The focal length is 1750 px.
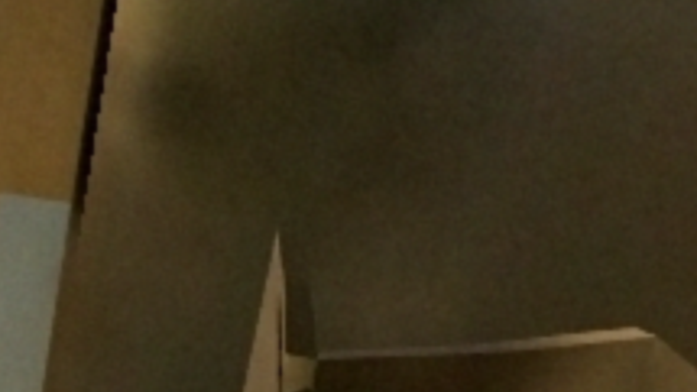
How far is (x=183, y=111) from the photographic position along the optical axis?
0.53m

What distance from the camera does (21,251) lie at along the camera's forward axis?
873 mm

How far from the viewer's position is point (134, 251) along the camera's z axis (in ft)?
1.82

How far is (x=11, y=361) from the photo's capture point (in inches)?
31.46

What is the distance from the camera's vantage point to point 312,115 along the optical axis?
0.52 metres

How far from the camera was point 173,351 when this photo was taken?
0.57m

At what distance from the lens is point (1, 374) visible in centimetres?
79.0

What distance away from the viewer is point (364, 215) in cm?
53.4

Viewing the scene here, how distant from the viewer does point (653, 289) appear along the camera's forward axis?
1.821 ft
